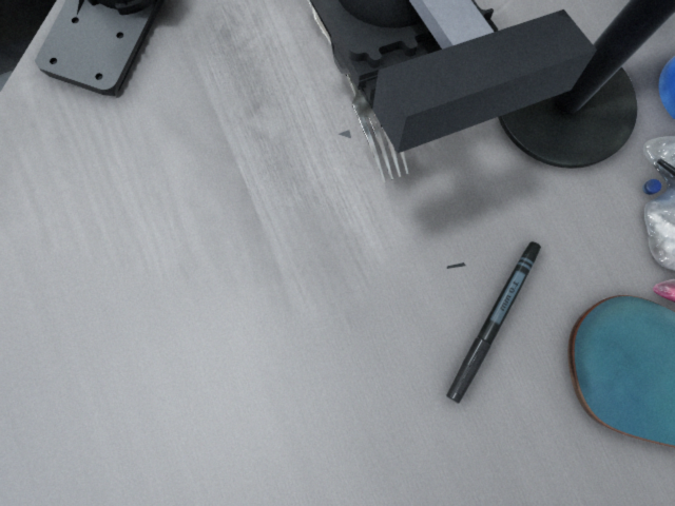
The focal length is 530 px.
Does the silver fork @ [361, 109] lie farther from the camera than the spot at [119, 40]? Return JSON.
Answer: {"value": false}
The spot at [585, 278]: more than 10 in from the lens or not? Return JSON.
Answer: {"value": true}
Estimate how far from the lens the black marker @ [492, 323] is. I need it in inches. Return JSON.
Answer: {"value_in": 15.4}
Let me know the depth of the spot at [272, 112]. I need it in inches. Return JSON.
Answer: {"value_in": 17.2}
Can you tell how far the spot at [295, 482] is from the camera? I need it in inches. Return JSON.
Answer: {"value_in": 14.8}
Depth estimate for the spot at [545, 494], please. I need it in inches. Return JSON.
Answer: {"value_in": 14.8}
